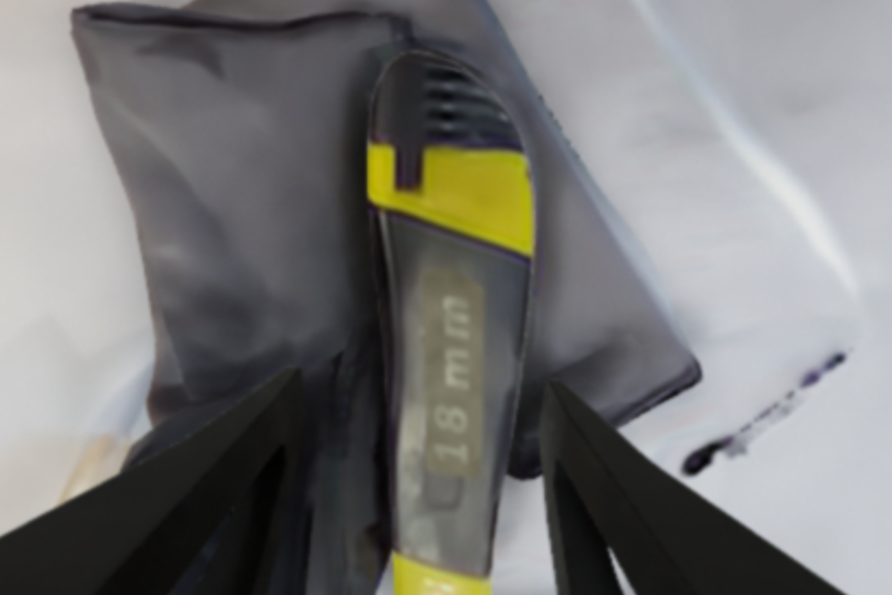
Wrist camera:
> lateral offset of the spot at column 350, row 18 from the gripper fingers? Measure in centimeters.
Left by 2.0cm.
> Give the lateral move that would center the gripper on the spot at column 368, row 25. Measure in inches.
Left by 0.6in.
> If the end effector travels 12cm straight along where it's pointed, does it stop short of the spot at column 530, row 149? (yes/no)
No.
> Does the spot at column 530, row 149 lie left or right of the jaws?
Right.
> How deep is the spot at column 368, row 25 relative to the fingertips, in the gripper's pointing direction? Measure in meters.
0.057m.
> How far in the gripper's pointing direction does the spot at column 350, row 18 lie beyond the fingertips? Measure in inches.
2.3in.
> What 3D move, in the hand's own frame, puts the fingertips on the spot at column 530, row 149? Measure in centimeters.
Right by 2.5cm, up by 3.4cm, forward by 5.6cm.
